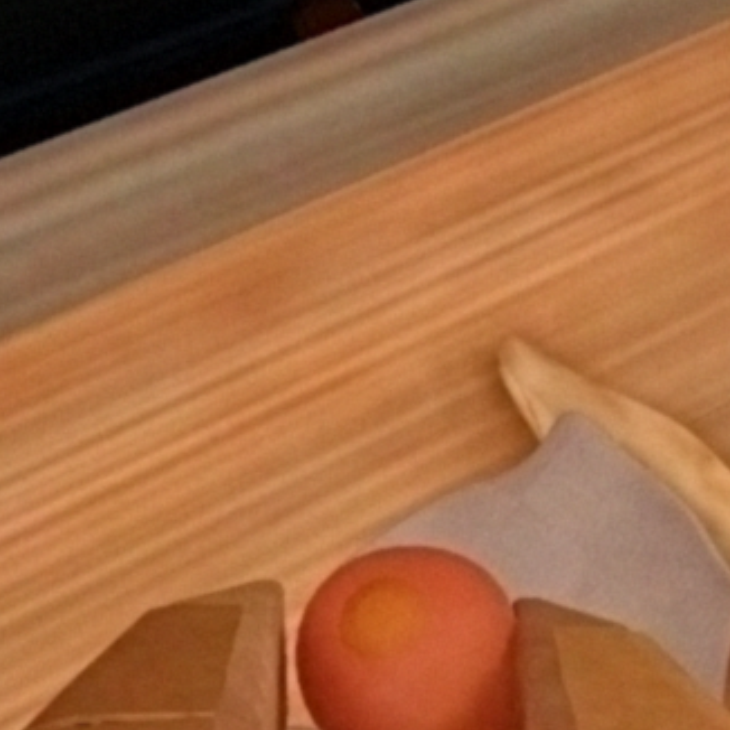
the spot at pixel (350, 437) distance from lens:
19.9 inches
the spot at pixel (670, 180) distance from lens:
22.1 inches
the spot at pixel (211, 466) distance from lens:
19.5 inches
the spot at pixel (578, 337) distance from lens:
20.9 inches
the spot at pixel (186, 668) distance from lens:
5.6 inches
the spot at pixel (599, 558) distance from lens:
18.8 inches
